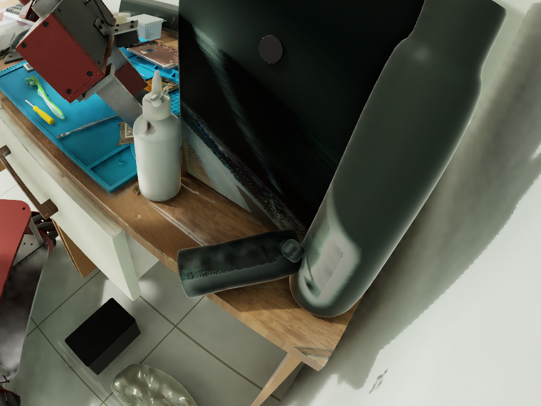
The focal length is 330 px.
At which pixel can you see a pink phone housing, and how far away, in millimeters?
[170,60], 512 millimeters

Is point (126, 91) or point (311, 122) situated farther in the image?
point (126, 91)

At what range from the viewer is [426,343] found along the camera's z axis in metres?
0.187

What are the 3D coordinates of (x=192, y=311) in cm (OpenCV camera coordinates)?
(-27.6, 37.7, 107.8)

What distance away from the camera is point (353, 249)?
18.9cm

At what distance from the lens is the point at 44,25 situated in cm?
18.1

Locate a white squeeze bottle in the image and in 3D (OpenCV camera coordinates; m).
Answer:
[148, 136], at (-0.101, -0.055, 0.253)

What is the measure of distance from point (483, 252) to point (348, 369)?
0.253m

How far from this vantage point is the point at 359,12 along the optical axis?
0.144 m

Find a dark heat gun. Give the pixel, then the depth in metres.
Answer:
[341, 268], 0.202 metres

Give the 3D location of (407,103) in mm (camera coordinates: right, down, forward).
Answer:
(60, -44, 131)

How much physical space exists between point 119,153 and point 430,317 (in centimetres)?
34.8

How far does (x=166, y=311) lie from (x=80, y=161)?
864 mm

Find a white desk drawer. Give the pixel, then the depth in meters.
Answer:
[121,260], 0.318 meters

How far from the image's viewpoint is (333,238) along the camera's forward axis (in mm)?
195

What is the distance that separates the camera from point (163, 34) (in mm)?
648

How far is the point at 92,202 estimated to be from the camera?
0.310 metres

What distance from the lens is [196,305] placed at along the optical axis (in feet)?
3.595

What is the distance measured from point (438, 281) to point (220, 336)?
934 millimetres

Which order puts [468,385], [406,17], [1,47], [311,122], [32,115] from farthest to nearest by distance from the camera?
[1,47] → [32,115] → [311,122] → [406,17] → [468,385]

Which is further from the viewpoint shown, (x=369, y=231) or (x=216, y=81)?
(x=216, y=81)
